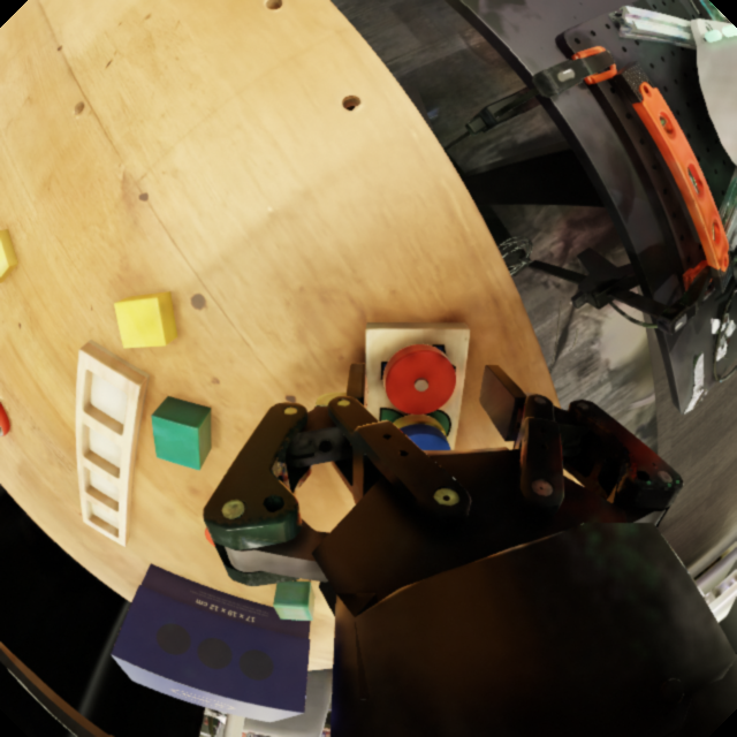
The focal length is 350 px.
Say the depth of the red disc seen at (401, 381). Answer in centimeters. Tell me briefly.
Maybe 17.0 cm.
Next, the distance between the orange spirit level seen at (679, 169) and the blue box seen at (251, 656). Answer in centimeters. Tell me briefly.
My estimate is 58.9 cm.
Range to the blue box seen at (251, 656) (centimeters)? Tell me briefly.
Around 24.6 cm.
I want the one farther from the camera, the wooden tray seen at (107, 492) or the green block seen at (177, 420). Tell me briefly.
Looks like the wooden tray.
